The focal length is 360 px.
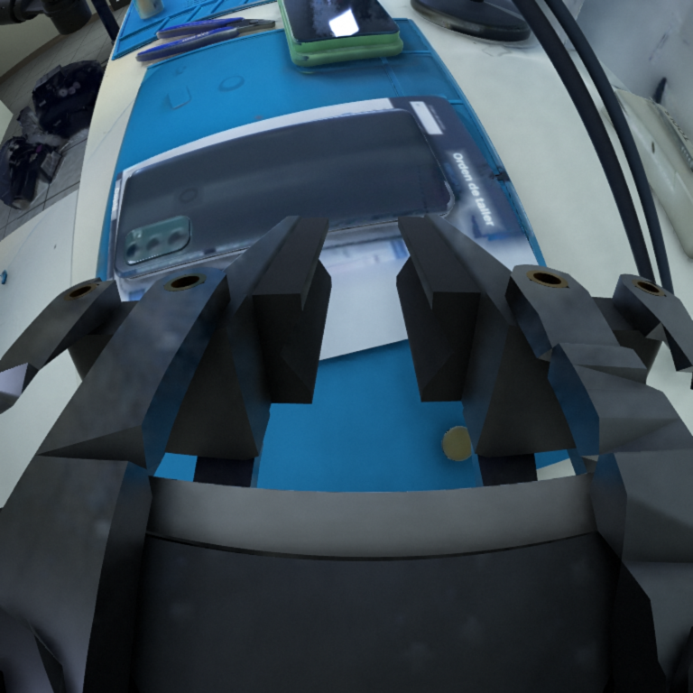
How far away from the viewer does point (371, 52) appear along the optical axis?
0.192 m

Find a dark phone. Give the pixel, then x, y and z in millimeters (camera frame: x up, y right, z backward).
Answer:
(181, 210), at (67, -81, -157)

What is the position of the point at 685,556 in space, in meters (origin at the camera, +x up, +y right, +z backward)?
(-0.012, 0.019, -0.011)

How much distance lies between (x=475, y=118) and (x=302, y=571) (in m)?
0.236

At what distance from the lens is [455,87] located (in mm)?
188

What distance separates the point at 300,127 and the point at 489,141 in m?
0.108

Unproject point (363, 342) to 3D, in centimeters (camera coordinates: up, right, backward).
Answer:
(0.2, 0.7, -14.6)

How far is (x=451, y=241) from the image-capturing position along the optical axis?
0.236 ft

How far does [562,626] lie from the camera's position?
13 millimetres

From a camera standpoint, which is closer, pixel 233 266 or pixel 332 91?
pixel 233 266

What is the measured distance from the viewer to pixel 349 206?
0.153 meters

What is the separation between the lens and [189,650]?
13mm

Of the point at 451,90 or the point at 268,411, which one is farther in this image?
the point at 451,90

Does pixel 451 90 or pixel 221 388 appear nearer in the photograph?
pixel 221 388

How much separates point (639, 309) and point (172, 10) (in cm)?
49.7

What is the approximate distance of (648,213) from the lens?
0.271 feet

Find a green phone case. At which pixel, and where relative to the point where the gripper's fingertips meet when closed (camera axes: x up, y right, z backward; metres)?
[395, 47], offset (0.183, 0.029, -0.089)

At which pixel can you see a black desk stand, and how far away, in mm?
[465, 13], 201 mm

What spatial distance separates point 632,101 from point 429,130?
0.178m

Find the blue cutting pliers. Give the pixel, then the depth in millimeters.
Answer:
(220, 27), 219 millimeters

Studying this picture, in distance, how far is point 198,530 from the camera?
21 millimetres
